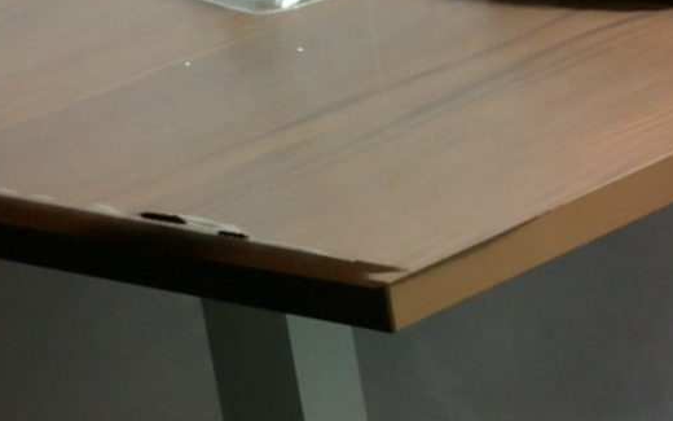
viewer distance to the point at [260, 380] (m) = 2.22
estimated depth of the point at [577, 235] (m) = 1.82
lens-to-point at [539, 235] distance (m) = 1.80
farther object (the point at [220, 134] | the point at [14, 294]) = point at [14, 294]
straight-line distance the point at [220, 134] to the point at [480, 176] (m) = 0.22
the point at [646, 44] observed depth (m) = 2.09
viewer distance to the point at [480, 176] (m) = 1.88
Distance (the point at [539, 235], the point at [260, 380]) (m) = 0.45
